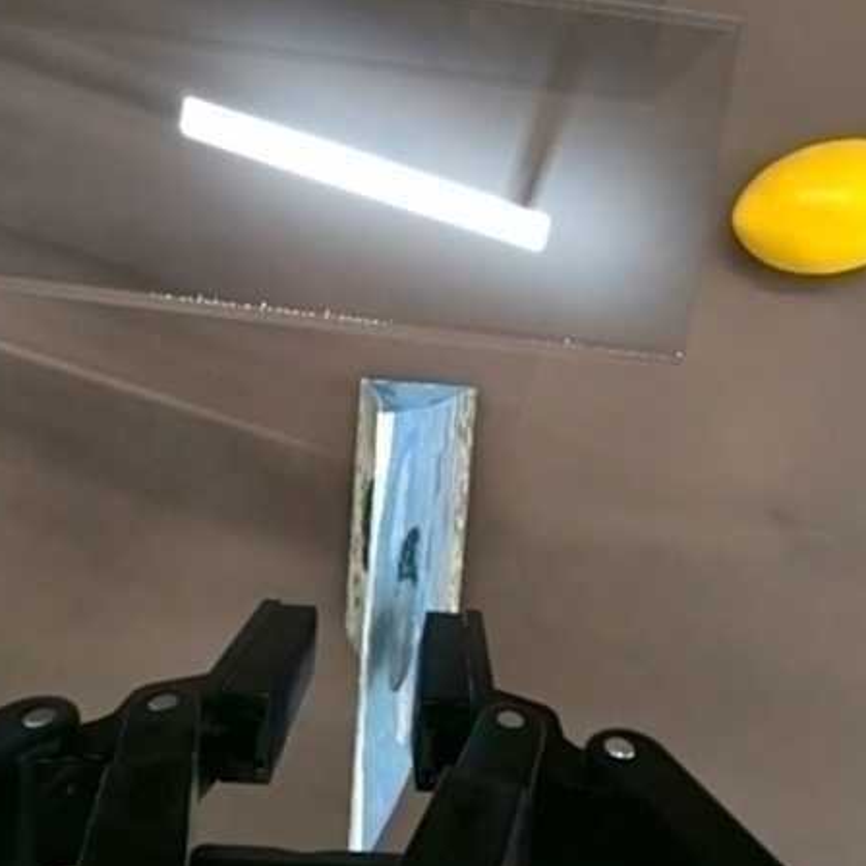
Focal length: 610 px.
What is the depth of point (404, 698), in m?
0.187
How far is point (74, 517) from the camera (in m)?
0.301
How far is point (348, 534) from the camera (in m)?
0.304
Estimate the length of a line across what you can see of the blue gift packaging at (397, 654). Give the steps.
Physical span ≈ 17.4 cm
Edge pixels: (385, 823), (418, 385)
Apparent span = √((418 - 385)² + (823 - 385)²) = 439 px
